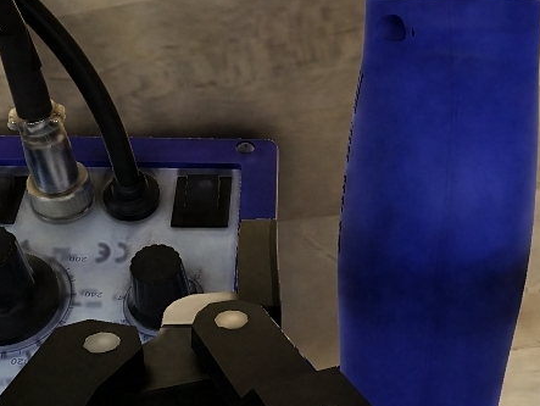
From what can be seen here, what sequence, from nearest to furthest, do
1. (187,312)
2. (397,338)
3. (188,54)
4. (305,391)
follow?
(305,391), (187,312), (397,338), (188,54)

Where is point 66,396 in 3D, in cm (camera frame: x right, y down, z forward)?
(-2.6, 2.5, 10.1)

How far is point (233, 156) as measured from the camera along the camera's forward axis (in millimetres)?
234

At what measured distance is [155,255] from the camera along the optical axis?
7.51 inches

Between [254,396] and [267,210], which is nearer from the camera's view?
[254,396]

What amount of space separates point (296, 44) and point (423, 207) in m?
0.094

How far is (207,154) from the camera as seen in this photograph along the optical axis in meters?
0.235

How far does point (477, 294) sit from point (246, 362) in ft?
0.184

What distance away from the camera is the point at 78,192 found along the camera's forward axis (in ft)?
0.707

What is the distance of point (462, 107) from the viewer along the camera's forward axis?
0.138 m

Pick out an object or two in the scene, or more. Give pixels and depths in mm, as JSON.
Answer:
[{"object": "heat gun", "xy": [458, 278], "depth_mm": 144}, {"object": "black cable", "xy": [101, 112], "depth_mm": 208}]

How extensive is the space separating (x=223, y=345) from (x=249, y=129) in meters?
0.138

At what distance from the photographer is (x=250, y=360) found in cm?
10.8

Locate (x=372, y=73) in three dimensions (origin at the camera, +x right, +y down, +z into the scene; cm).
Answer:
(1.9, -2.4, 15.0)

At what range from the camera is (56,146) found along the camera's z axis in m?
0.205

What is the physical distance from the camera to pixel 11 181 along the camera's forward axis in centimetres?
22.7

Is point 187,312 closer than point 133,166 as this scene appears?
Yes

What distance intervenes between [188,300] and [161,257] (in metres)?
0.058
